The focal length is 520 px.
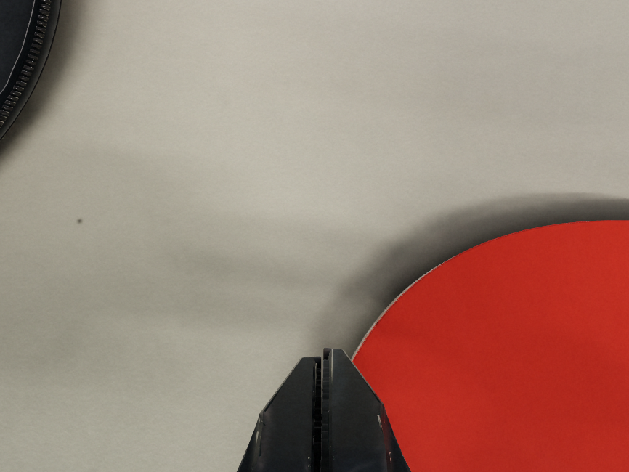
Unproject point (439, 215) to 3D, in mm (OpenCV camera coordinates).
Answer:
(39, -6, 159)

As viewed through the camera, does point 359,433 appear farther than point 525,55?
No

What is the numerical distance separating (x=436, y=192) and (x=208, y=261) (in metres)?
0.073

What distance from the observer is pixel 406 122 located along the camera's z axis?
16.3 cm

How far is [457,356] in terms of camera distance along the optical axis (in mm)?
138

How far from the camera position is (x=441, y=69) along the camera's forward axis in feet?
0.544

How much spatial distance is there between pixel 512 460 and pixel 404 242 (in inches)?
2.57

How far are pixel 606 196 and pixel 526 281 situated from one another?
44 mm

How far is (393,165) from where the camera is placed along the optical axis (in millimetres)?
161

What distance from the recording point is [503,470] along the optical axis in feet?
0.436

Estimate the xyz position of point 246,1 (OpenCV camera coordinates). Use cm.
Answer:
(-2.3, -7.8, 17.1)

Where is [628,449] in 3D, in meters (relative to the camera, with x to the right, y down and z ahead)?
(0.081, 0.055, 0.132)

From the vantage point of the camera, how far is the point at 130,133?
0.542 ft

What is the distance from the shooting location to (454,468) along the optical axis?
0.439 ft

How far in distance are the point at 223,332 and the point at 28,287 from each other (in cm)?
6.1

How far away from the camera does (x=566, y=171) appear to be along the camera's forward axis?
0.160 metres

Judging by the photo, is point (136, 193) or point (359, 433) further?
point (136, 193)

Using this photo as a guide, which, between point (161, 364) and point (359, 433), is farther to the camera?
point (161, 364)

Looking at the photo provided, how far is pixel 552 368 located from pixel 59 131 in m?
0.162

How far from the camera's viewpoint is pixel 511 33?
0.167 m

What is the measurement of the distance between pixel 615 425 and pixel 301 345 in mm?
86
